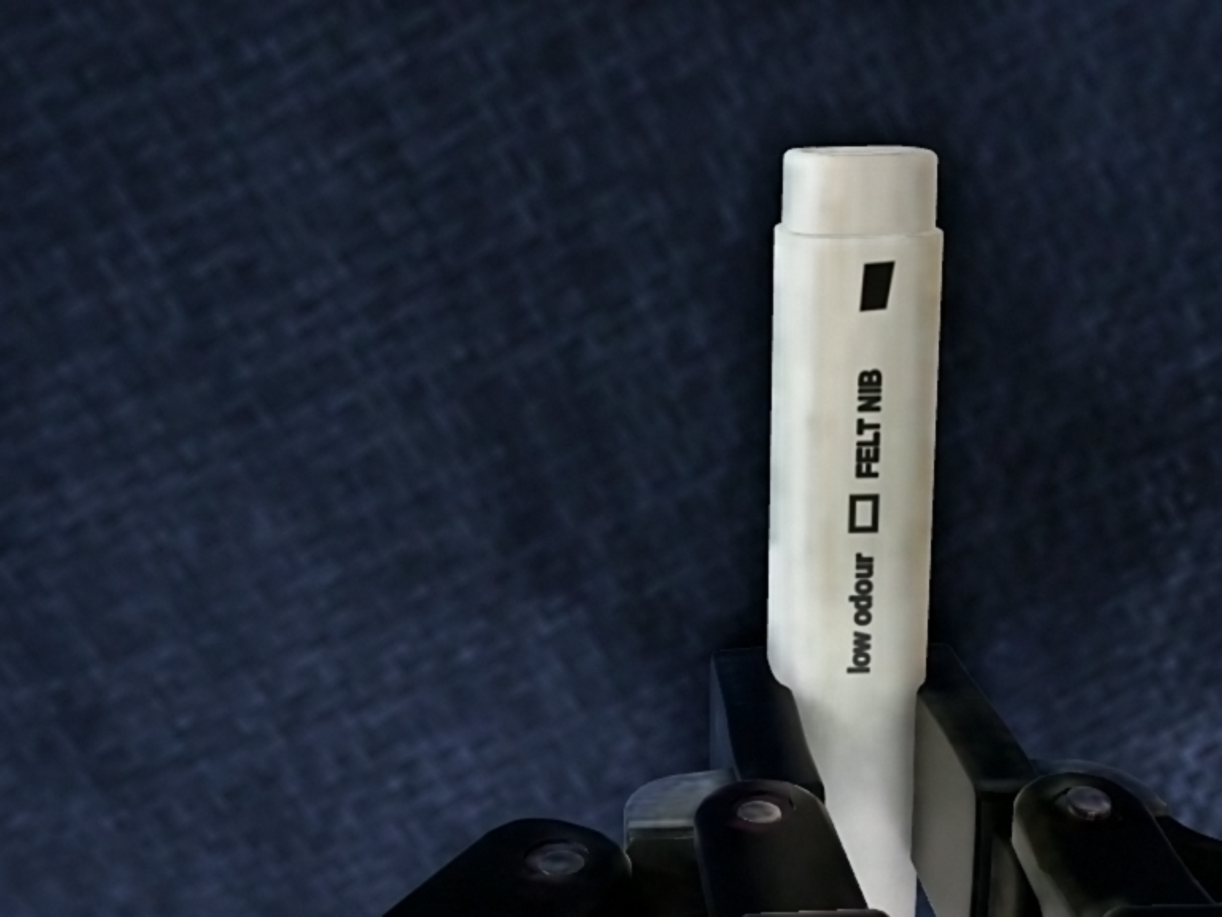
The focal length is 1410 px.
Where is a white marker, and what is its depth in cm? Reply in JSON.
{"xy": [821, 588], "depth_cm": 15.0}
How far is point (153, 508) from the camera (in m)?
0.16
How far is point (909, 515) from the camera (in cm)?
14.8
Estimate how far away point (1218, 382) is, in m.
0.16
